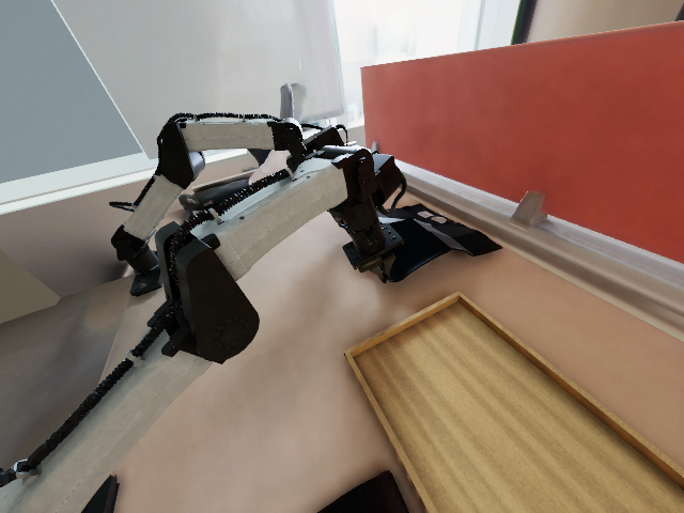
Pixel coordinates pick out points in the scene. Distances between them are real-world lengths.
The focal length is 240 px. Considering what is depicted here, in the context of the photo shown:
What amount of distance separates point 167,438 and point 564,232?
825 millimetres

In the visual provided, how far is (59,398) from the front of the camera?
127.5 centimetres

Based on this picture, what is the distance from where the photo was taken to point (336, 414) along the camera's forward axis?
359 millimetres

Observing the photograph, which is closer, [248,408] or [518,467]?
[518,467]

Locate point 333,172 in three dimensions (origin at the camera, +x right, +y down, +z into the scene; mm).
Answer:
(-10, -101, 294)

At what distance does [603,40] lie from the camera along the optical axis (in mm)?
376

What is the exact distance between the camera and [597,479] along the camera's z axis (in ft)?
0.869

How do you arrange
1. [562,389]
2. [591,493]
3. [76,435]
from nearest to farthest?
[76,435], [591,493], [562,389]

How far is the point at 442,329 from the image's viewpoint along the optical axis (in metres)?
0.431

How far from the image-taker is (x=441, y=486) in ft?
0.913

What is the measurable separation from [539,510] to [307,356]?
336 millimetres

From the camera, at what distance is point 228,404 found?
393mm

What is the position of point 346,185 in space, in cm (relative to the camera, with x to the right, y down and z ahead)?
(0.6, -9.3, 31.8)

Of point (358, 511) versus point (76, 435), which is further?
point (358, 511)

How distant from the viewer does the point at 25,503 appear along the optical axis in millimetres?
188

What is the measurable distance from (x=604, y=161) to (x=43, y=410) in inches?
91.71

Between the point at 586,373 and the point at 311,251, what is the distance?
58.3cm
